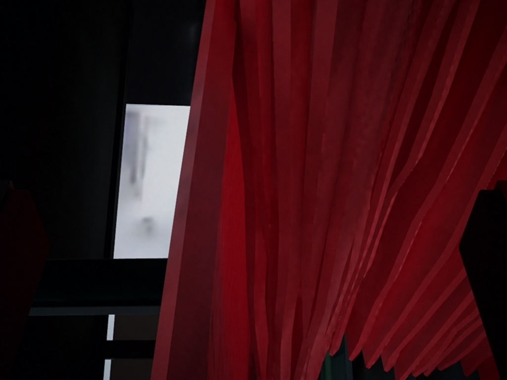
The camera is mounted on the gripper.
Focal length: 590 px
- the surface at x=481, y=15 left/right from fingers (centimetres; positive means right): +5.3
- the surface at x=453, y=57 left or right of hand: right
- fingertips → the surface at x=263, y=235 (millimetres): 29
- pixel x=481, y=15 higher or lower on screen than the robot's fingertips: higher
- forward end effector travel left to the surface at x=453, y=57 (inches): 1.9
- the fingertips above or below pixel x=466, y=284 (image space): above
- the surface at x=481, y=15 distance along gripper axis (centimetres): 5.8
